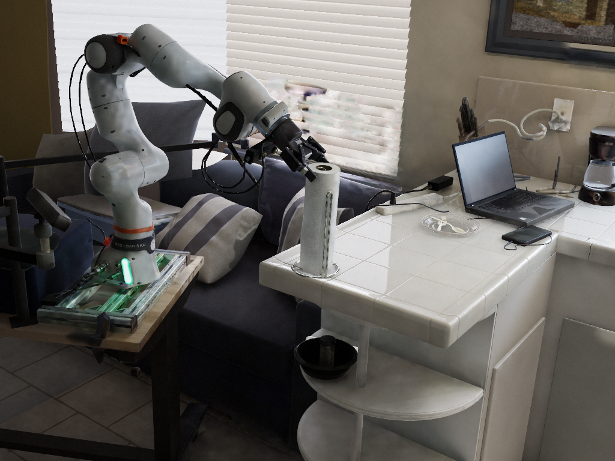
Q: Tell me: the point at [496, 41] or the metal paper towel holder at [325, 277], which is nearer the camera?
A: The metal paper towel holder at [325, 277].
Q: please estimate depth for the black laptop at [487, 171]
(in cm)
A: Roughly 253 centimeters.
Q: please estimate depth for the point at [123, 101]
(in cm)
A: Roughly 204 centimeters.
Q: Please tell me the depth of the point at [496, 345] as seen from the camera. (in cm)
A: Roughly 201 centimeters.
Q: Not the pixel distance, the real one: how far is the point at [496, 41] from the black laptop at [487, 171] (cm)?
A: Roughly 60 centimeters.
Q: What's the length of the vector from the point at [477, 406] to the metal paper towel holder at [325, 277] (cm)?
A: Roughly 59 centimeters.
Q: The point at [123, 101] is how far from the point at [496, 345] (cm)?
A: Roughly 123 centimeters.
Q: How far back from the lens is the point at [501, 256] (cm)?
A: Roughly 209 centimeters.
